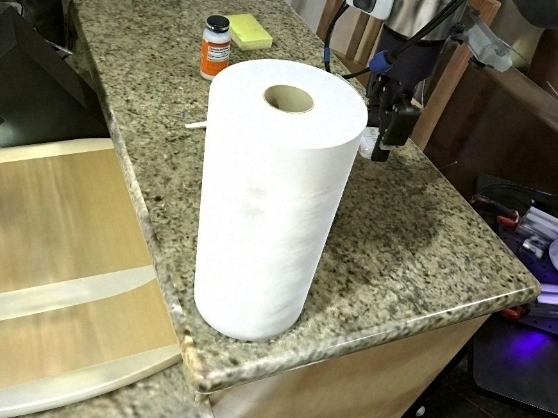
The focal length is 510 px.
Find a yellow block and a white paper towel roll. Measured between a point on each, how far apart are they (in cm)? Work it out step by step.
Yellow block: pixel (247, 31), depth ≈ 105.8 cm
White paper towel roll: pixel (270, 168), depth ≈ 40.4 cm
Gap in the image plane ≈ 38.1 cm
Depth gap = 105.8 - 40.4 = 65.4 cm
Distance = sqrt(gap in the image plane^2 + depth gap^2) = sqrt(38.1^2 + 65.4^2) = 75.7 cm
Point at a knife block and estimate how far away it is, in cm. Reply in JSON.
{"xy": [50, 111], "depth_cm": 88.2}
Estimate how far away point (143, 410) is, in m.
0.641
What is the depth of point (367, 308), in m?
0.644
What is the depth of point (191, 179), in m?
0.769
